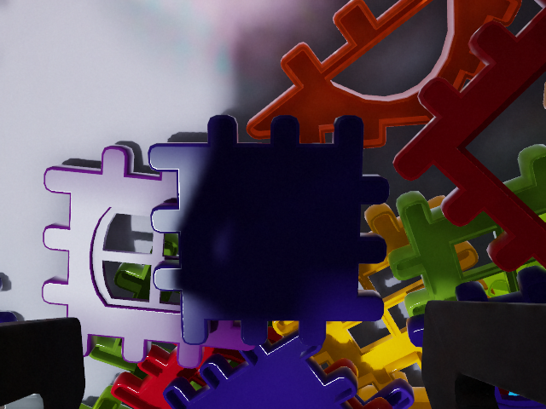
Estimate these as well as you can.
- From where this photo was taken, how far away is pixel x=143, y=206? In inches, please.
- 4.4 in
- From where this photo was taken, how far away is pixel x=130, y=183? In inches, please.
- 4.4 in
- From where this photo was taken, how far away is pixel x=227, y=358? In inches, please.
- 5.2 in
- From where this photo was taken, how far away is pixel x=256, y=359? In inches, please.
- 4.9 in
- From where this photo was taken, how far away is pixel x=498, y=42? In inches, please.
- 3.6 in
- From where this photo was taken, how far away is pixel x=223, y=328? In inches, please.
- 4.6 in
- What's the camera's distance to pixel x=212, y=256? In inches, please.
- 4.3 in
